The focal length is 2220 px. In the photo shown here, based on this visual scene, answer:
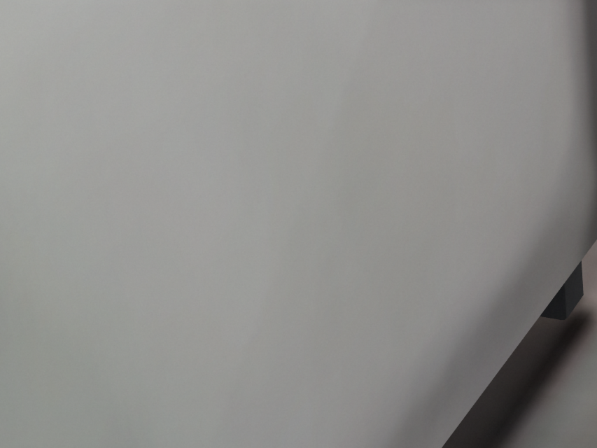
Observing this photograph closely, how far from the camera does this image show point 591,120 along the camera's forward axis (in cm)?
76.7

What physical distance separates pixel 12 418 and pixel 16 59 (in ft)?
0.258

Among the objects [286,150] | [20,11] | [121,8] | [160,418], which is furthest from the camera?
[286,150]

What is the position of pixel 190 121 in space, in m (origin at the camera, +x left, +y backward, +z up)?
(0.026, -0.528, 0.024)

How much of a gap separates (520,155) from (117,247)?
23.7 cm

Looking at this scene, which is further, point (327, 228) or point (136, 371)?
point (327, 228)

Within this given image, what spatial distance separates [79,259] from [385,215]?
156mm

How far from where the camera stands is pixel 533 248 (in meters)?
0.737

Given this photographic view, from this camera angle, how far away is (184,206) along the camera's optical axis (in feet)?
1.742

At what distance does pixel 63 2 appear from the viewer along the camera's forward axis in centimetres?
47.3

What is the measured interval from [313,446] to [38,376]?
0.469 ft

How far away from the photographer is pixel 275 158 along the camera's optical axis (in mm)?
568

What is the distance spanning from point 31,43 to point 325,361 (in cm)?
17.6

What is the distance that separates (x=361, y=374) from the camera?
0.633 metres

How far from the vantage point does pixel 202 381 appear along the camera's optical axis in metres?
0.552

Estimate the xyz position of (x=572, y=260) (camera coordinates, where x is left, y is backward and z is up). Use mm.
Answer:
(-95, -770, -12)

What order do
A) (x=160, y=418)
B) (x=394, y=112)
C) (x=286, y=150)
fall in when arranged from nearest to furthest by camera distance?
1. (x=160, y=418)
2. (x=286, y=150)
3. (x=394, y=112)

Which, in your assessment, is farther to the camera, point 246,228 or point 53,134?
point 246,228

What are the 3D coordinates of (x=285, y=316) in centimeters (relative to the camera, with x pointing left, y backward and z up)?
(0.3, -58.6, -2.4)

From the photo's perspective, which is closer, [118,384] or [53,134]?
[53,134]

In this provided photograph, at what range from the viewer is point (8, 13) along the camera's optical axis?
0.457 metres

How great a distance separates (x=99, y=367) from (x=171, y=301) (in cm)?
3.2

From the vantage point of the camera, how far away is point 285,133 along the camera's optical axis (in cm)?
57.1
